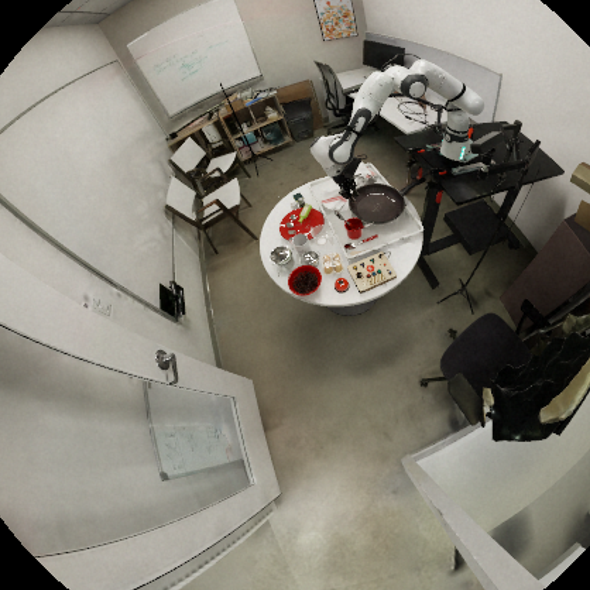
more remote of the black frying pan at (377, 199) and the spot at (525, 230):
The spot at (525, 230).
more remote of the wooden control board at (367, 277) and the spot at (199, 280):
The spot at (199, 280).
more remote of the office chair at (476, 371) and the coat at (532, 417):
The office chair.
more remote of the spot at (490, 353) and the armchair at (230, 194):
The armchair at (230, 194).
more remote of the spot at (345, 390) and the spot at (383, 216):
The spot at (345, 390).
more remote of the spot at (415, 123) and the spot at (390, 504):
The spot at (415, 123).
spatial distance the armchair at (230, 194) to the wooden control board at (367, 277):
1.70 m.
